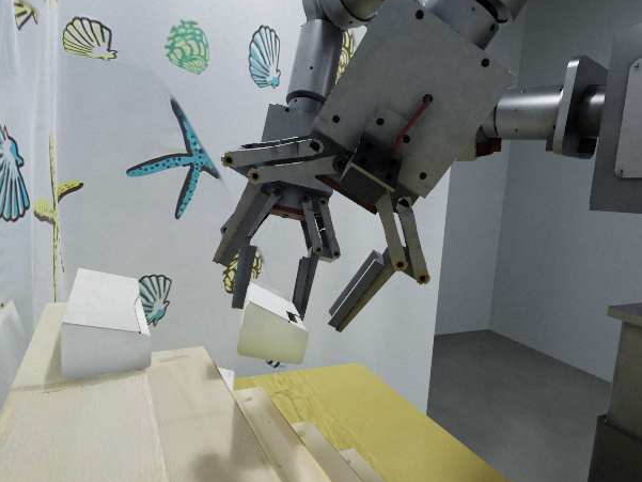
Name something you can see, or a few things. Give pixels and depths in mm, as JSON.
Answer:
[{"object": "white flat case", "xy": [265, 335], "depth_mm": 279}, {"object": "white rectangular box", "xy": [114, 339], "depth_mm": 246}]

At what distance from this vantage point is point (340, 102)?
0.744 ft

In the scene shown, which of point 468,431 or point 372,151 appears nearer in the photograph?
point 372,151

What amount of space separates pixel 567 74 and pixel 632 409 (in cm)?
54.2

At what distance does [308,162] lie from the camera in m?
0.245

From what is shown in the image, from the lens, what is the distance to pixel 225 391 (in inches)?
13.72

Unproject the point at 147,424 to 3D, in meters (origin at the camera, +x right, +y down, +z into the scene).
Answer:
(-0.085, 0.090, 0.197)

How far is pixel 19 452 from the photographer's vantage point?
6.79 inches

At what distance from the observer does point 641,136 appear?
0.585 meters

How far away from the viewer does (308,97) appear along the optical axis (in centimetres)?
42.7

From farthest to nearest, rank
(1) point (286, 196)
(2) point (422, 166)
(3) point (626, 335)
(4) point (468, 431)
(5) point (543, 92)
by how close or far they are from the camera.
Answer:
(4) point (468, 431) → (5) point (543, 92) → (3) point (626, 335) → (1) point (286, 196) → (2) point (422, 166)

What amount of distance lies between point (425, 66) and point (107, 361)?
252mm

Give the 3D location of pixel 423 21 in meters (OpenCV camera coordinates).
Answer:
(0.053, -0.113, 0.210)

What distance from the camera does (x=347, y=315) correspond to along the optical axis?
0.289 metres

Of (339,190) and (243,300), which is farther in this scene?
(243,300)

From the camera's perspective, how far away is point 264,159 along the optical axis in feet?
0.807

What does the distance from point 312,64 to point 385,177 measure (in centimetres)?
26.7

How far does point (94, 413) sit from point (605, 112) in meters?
0.766
